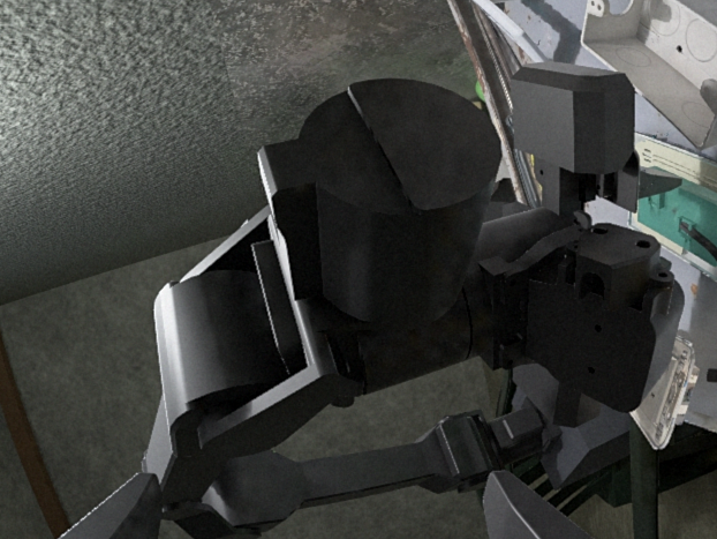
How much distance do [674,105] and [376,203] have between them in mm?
203

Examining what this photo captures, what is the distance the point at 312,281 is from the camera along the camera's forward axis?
0.535 feet

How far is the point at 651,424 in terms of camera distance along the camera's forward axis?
27.2 centimetres

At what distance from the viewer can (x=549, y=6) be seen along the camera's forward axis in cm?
34.3

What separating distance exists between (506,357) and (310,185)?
12.5 cm

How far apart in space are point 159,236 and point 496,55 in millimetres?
1504

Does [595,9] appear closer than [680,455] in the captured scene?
Yes

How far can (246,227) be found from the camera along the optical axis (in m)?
0.199

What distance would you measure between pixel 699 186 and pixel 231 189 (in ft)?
3.697

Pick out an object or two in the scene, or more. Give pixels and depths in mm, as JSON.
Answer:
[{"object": "outlet", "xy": [704, 233], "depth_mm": 242}]

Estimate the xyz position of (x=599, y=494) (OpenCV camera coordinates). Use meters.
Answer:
(0.507, 0.459, 0.906)

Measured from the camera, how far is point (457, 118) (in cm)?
14.2

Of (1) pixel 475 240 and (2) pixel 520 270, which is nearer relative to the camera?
(1) pixel 475 240

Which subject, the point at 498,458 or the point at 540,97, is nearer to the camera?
the point at 540,97

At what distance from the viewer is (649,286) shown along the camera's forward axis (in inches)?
6.19

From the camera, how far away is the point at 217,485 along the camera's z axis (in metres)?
0.377

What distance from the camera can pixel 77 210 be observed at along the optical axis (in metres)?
0.906

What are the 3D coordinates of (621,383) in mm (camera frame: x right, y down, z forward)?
(101, 43, 174)
